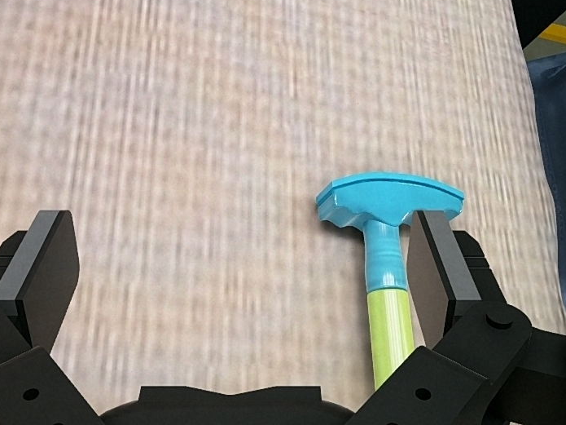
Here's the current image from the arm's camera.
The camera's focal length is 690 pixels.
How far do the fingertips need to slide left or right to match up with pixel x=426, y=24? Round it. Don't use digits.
Right four inches
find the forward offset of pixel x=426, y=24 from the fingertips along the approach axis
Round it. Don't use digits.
Ten inches
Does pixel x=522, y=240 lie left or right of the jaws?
Right
